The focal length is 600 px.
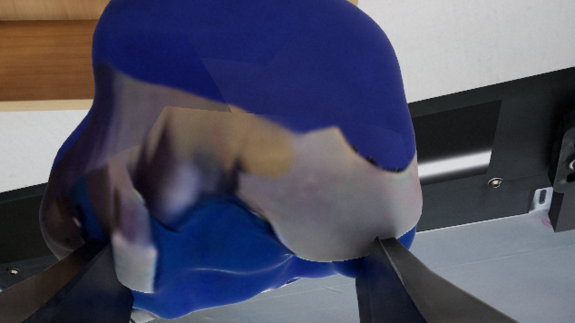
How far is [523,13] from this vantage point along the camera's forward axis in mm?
281

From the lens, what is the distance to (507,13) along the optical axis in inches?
11.02

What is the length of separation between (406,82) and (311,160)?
0.688 feet

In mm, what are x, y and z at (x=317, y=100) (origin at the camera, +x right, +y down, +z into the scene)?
(6, -12, 118)

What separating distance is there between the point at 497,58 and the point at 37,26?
0.22 meters

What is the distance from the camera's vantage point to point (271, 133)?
115 millimetres

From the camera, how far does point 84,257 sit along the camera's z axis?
0.12 metres

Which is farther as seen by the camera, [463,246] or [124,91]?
[463,246]

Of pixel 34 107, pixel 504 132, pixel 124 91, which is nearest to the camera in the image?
pixel 124 91

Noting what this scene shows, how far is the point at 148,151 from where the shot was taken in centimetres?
11.8

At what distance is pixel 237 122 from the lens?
0.376 feet

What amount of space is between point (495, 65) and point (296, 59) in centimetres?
21.8

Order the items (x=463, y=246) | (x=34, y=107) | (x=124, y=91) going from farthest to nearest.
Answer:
1. (x=463, y=246)
2. (x=34, y=107)
3. (x=124, y=91)

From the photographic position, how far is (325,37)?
0.12 meters

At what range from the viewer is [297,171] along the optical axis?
115mm

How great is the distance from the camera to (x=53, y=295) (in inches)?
3.74

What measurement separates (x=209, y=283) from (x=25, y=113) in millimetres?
214

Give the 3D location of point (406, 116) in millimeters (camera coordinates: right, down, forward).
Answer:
(25, -10, 127)

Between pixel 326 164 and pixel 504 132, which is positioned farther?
pixel 504 132

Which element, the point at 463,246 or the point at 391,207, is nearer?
the point at 391,207

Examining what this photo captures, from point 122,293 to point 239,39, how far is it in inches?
2.50

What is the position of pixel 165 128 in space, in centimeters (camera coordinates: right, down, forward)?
(-2.4, -0.6, 11.7)

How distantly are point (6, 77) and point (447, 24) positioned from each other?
0.20 metres
